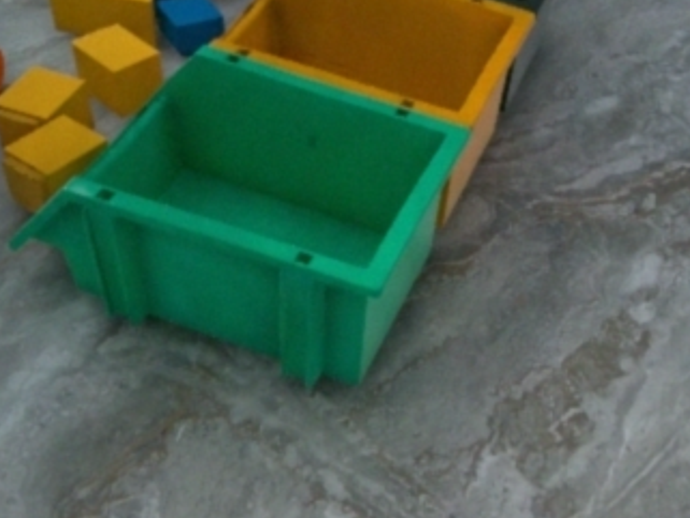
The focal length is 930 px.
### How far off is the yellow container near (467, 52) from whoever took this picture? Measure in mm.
554 mm

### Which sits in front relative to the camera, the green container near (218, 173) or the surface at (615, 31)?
the green container near (218, 173)

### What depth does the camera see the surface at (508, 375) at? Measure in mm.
443 mm

